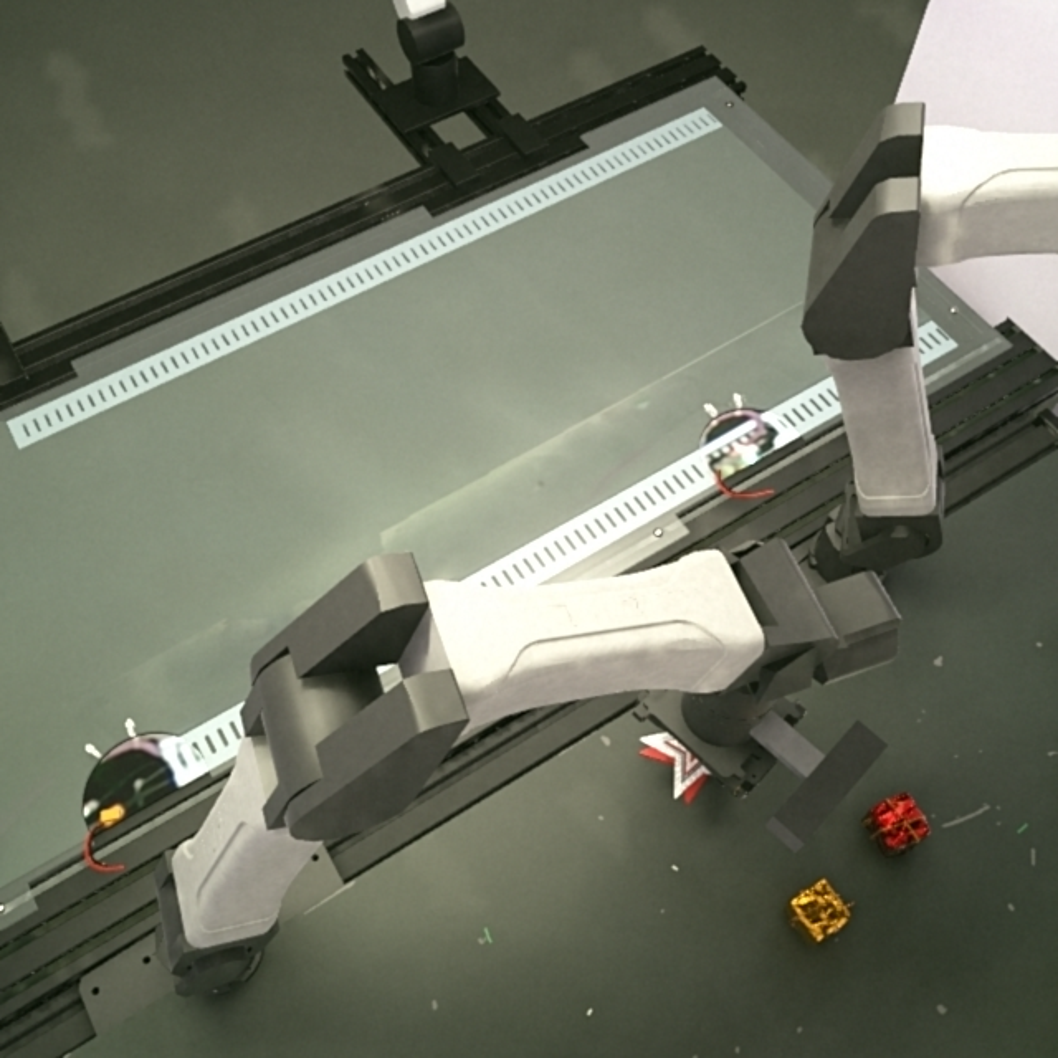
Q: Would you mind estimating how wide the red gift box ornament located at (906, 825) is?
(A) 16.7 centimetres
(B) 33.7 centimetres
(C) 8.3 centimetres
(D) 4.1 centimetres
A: (D)
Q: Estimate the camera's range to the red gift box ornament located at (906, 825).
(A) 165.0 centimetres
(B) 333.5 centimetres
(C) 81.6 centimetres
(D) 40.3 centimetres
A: (C)
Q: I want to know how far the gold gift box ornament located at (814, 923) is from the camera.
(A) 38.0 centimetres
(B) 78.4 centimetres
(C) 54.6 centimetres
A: (B)
